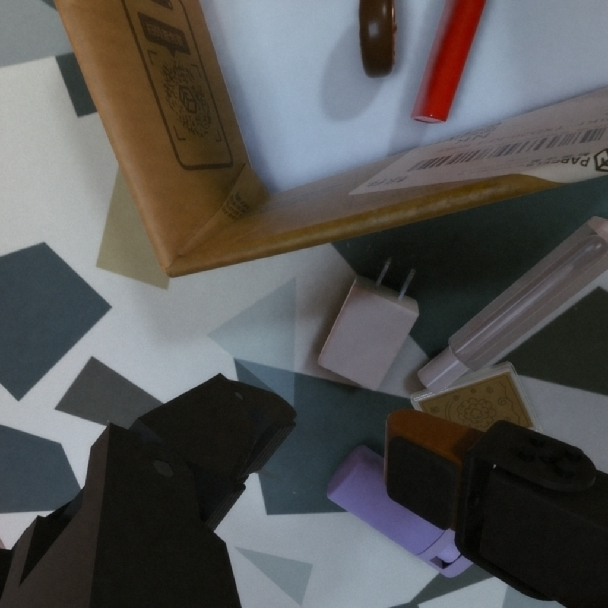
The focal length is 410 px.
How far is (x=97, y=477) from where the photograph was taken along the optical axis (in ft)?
0.184

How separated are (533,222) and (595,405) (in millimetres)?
103

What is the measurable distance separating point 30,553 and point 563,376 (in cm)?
23.0

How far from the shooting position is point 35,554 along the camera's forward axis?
60 millimetres

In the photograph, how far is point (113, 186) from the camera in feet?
0.761

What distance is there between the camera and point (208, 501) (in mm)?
76

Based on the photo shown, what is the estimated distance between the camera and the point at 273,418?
12.2 centimetres

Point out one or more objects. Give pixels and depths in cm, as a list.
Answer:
- clear tube (561, 275): 17.8 cm
- white wall charger (371, 306): 19.6 cm

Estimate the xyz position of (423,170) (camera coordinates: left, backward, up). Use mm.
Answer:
(-38, -130, 43)

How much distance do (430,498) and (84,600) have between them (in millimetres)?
99

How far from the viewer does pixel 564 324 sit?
202mm

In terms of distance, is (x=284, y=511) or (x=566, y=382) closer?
(x=566, y=382)

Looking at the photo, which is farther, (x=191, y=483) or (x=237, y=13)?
(x=237, y=13)

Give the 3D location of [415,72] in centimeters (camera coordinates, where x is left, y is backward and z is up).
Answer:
(-4.7, -17.0, 9.7)

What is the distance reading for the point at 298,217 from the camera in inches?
5.00

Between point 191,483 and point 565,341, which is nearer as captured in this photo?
point 191,483

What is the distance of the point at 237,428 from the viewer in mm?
96

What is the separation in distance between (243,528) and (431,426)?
225mm
